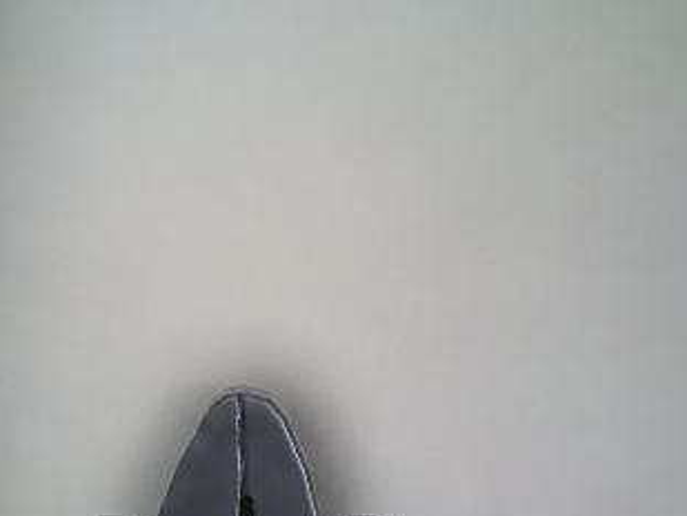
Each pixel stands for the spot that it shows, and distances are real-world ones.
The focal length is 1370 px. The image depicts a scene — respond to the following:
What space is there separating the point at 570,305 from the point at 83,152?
6.9cm

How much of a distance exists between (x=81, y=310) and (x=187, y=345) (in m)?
0.015

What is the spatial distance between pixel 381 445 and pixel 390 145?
0.041 metres

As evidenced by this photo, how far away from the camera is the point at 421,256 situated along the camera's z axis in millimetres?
186

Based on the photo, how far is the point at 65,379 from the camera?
18.3 cm

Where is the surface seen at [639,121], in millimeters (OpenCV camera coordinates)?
(40, -18, 188)

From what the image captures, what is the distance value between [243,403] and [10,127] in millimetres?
49

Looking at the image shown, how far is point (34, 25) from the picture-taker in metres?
0.183

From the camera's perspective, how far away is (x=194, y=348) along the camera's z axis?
7.26 inches

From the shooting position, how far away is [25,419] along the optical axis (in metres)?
0.183

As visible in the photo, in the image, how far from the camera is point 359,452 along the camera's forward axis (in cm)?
18.6

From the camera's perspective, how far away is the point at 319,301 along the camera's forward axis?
18.5 centimetres

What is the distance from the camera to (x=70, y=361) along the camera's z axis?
0.183 meters

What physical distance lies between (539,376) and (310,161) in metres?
0.043

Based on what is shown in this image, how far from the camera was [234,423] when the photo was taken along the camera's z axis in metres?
0.175

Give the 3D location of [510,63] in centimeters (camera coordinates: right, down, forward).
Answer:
(2.2, -2.6, 18.7)

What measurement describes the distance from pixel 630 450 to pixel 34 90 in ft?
0.310

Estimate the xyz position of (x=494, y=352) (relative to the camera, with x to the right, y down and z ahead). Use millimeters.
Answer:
(21, 13, 187)
